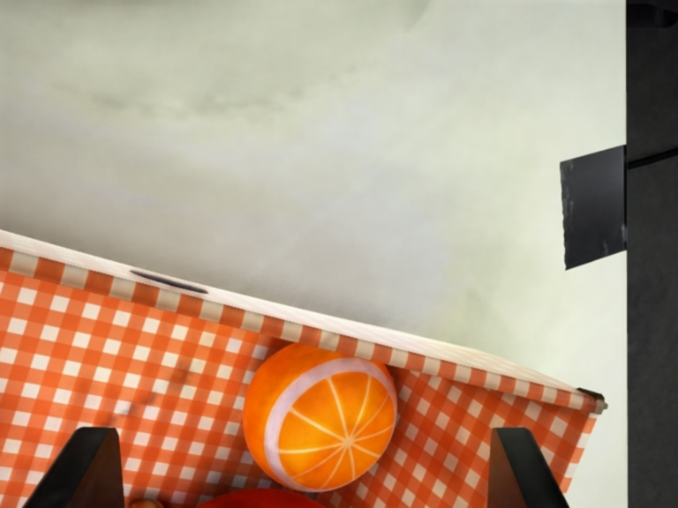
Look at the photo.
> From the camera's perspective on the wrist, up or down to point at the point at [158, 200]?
up
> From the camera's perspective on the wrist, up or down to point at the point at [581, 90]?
up
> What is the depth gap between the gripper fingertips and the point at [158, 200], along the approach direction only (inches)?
5.2
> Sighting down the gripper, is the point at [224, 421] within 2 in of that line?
Nope.
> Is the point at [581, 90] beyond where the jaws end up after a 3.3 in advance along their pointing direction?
Yep.
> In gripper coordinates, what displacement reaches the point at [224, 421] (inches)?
left: 1.5, down: 2.5, forward: 5.3
